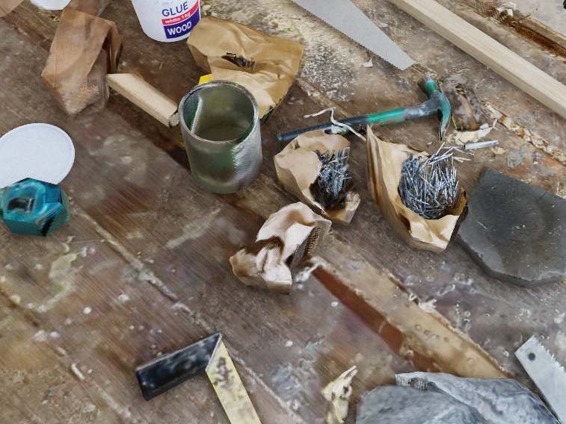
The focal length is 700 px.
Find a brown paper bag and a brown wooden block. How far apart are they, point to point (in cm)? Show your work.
Brown paper bag: pixel (239, 61), depth ≈ 106.4 cm
Brown wooden block: pixel (84, 47), depth ≈ 104.9 cm
Difference in the image plane ≈ 23.1 cm
Depth difference = 106.4 - 104.9 = 1.5 cm
Straight-line distance = √(difference in the image plane² + depth difference²) = √(23.1² + 1.5²) = 23.1 cm
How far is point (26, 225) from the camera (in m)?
0.94
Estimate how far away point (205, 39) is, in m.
1.06
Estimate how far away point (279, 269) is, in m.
0.86
